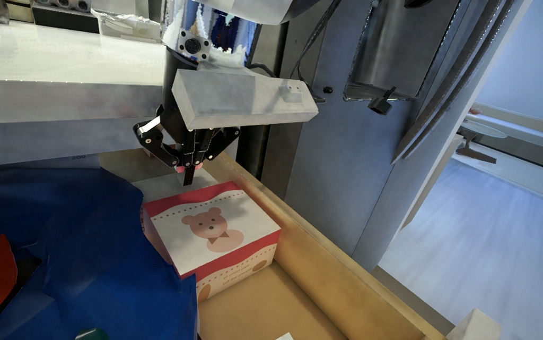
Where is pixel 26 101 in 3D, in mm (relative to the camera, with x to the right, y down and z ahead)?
(-225, -63, 228)

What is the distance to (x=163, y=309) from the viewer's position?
0.682 ft

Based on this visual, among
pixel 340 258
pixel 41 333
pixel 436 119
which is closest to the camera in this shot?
pixel 41 333

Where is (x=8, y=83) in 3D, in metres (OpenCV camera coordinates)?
(-0.229, -0.075, 0.215)

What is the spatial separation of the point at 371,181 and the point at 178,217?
0.486 meters

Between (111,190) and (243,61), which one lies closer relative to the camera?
(243,61)

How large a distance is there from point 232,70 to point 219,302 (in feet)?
0.812

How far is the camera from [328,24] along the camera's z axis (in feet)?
1.009

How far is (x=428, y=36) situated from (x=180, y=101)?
0.575m

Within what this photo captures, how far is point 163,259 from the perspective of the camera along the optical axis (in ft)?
0.825

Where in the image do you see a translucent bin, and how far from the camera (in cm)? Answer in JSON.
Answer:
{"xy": [146, 31], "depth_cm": 60.1}

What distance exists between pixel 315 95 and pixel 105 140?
0.275 m

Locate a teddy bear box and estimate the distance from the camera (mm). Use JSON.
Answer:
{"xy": [209, 228], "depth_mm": 288}

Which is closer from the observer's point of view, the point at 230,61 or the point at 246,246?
the point at 230,61

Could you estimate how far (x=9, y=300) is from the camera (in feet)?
0.636

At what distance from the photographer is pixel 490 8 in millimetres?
468

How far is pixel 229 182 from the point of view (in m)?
0.376

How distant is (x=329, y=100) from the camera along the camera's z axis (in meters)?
0.371

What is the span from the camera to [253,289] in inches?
12.02
